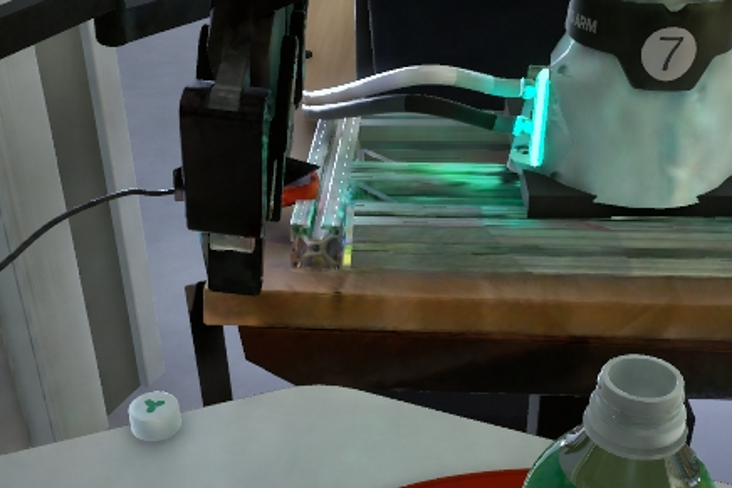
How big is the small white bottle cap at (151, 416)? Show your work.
Real span ≈ 3.0 cm
Endpoints: (129, 416), (179, 416)
Span in pixels = 179 - 129 = 50 px
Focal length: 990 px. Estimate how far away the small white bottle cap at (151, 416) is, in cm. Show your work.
Depth = focal length * real span / span in pixels = 990 * 3.0 / 50 = 59.4 cm
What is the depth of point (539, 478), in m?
0.330
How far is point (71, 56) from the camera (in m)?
1.463
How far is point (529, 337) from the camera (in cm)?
72.4
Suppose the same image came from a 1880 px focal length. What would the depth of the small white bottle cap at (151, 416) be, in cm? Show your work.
Depth = focal length * real span / span in pixels = 1880 * 3.0 / 50 = 112.8 cm
